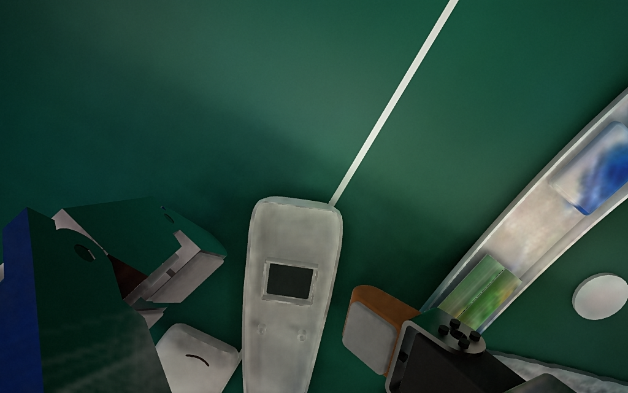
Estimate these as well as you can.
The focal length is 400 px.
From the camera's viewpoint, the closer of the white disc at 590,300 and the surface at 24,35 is the surface at 24,35.
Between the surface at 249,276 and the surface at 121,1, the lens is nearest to the surface at 121,1.
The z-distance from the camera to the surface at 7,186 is 178 millimeters.
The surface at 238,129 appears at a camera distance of 169 millimeters.
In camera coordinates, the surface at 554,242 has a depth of 185 millimeters.
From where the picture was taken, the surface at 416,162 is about 174 millimeters away.
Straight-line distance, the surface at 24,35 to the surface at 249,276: 132 millimeters.
